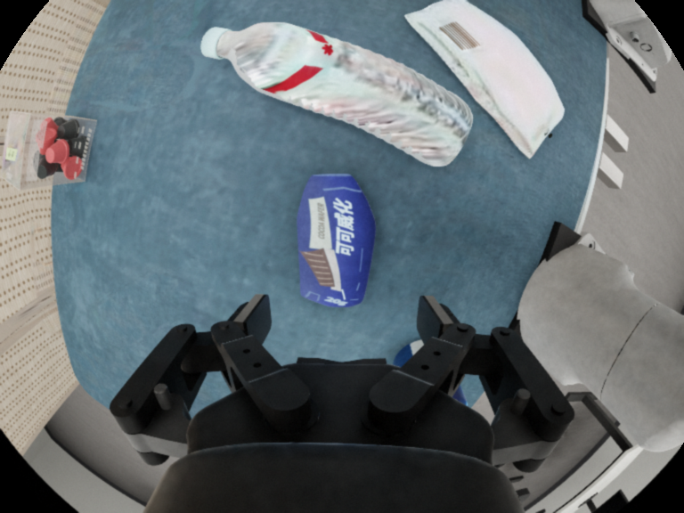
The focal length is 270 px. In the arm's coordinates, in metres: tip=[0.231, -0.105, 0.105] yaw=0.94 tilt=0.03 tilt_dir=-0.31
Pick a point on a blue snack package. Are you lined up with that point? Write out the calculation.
Blue snack package: at (321, 237)
Going straight down, the gripper lands at: (344, 265)
Offset right in the image ~ -0.020 m
Offset up in the image ~ 0.024 m
Image right, in the arm's axes = (cos(yaw), sin(yaw)) = (cos(0.94), sin(0.94)) = (0.590, 0.808)
Image up, in the arm's axes = (-sin(yaw), cos(yaw)) = (-0.808, 0.590)
Move = offset right * image right + offset up * image up = -0.020 * (0.590, 0.808) + 0.024 * (-0.808, 0.590) = (-0.031, -0.002) m
New position = tip + move = (0.231, -0.105) + (-0.031, -0.002) = (0.200, -0.107) m
Length of the move = sqrt((-0.031)**2 + (-0.002)**2) = 0.031 m
Lined up (within 0.02 m)? 0.031 >= 0.02, so no
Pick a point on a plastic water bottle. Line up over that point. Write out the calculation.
Plastic water bottle: at (384, 102)
Going straight down, the gripper lands at: (344, 265)
Offset right in the image ~ 0.027 m
Offset up in the image ~ 0.127 m
Image right, in the arm's axes = (cos(yaw), sin(yaw)) = (cos(0.94), sin(0.94)) = (0.590, 0.808)
Image up, in the arm's axes = (-sin(yaw), cos(yaw)) = (-0.808, 0.590)
Move = offset right * image right + offset up * image up = 0.027 * (0.590, 0.808) + 0.127 * (-0.808, 0.590) = (-0.087, 0.097) m
New position = tip + move = (0.231, -0.105) + (-0.087, 0.097) = (0.144, -0.008) m
Length of the move = sqrt((-0.087)**2 + 0.097**2) = 0.130 m
Lined up already (within 0.02 m)? 0.130 >= 0.02, so no
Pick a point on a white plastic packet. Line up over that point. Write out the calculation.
White plastic packet: at (461, 28)
Going straight down, the gripper lands at: (344, 265)
Offset right in the image ~ 0.113 m
Offset up in the image ~ 0.234 m
Image right, in the arm's axes = (cos(yaw), sin(yaw)) = (cos(0.94), sin(0.94)) = (0.590, 0.808)
Image up, in the arm's axes = (-sin(yaw), cos(yaw)) = (-0.808, 0.590)
Move = offset right * image right + offset up * image up = 0.113 * (0.590, 0.808) + 0.234 * (-0.808, 0.590) = (-0.122, 0.229) m
New position = tip + move = (0.231, -0.105) + (-0.122, 0.229) = (0.109, 0.124) m
Length of the move = sqrt((-0.122)**2 + 0.229**2) = 0.259 m
Lined up already (within 0.02 m)? 0.259 >= 0.02, so no
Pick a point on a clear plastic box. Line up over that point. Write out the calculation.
Clear plastic box: at (67, 156)
Going straight down, the gripper lands at: (344, 265)
Offset right in the image ~ -0.329 m
Offset up in the image ~ 0.136 m
Image right, in the arm's axes = (cos(yaw), sin(yaw)) = (cos(0.94), sin(0.94)) = (0.590, 0.808)
Image up, in the arm's axes = (-sin(yaw), cos(yaw)) = (-0.808, 0.590)
Move = offset right * image right + offset up * image up = -0.329 * (0.590, 0.808) + 0.136 * (-0.808, 0.590) = (-0.304, -0.186) m
New position = tip + move = (0.231, -0.105) + (-0.304, -0.186) = (-0.073, -0.291) m
Length of the move = sqrt((-0.304)**2 + (-0.186)**2) = 0.356 m
Lined up already (within 0.02 m)? 0.356 >= 0.02, so no
